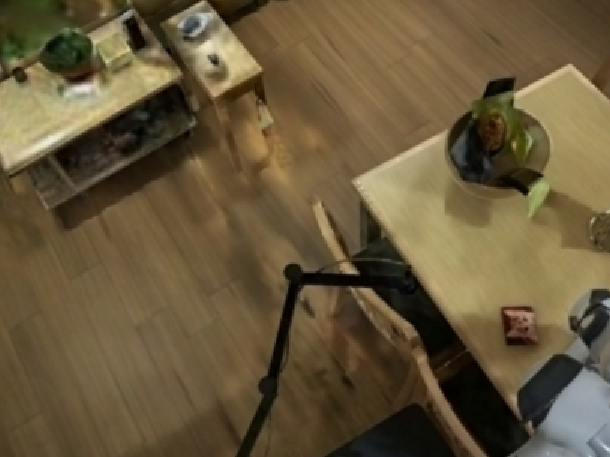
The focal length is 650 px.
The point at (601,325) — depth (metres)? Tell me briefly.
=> Somewhere near 1.09 metres.
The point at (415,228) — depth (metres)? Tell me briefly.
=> Somewhere near 1.79 metres.
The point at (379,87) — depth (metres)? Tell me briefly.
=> Somewhere near 2.98 metres.
